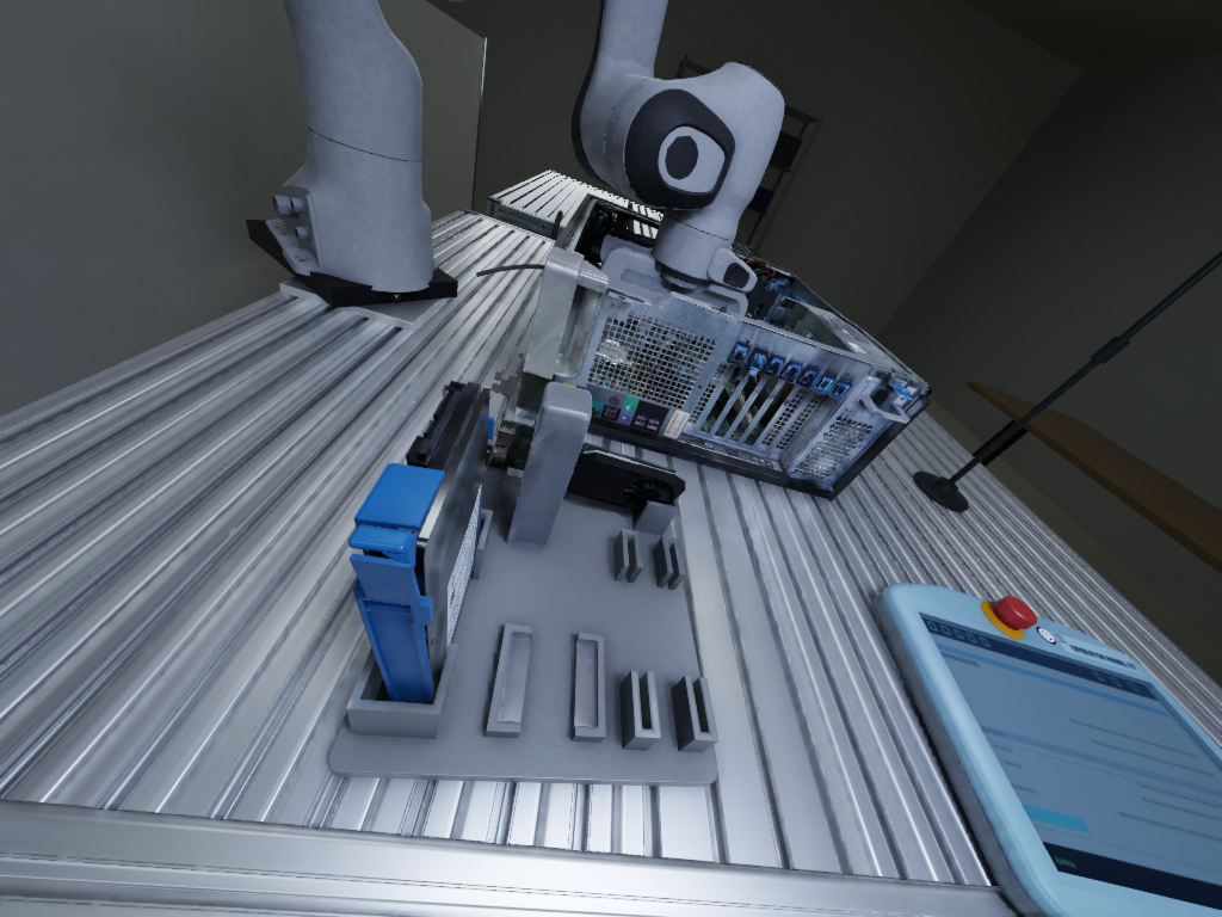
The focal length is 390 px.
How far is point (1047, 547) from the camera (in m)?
0.61
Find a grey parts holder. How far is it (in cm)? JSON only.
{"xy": [613, 635], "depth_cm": 27.7}
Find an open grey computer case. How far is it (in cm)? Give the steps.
Position in the image: (835, 373)
Edge pixels: (537, 300), (926, 406)
Span in the image = √((926 - 537)² + (406 - 300)²) = 403 px
Real span ≈ 42.6 cm
Distance from the camera = focal length × real span / span in the image = 390 × 42.6 / 403 = 41.2 cm
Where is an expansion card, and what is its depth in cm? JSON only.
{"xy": [592, 467], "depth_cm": 30.7}
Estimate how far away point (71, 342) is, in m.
0.79
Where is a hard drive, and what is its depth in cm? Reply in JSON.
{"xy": [412, 622], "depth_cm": 14.0}
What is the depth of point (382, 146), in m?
0.42
